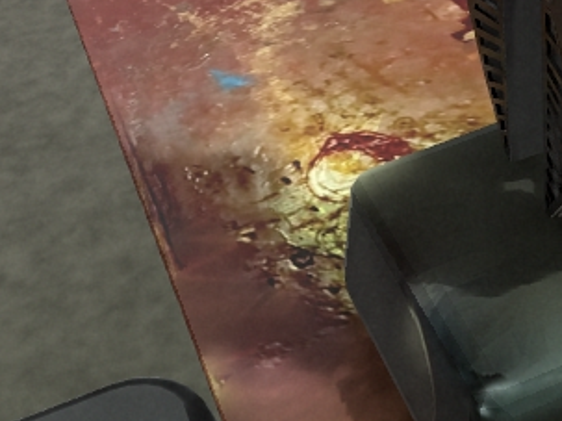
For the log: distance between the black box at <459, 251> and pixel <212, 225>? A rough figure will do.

Approximately 0.13 metres.

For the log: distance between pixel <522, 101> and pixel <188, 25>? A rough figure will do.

Approximately 0.24 metres.

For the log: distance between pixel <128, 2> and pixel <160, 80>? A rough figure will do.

Approximately 0.07 metres.

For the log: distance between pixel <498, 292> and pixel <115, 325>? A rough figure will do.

Approximately 1.16 metres.

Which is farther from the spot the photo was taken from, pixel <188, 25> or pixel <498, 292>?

Pixel <188, 25>.

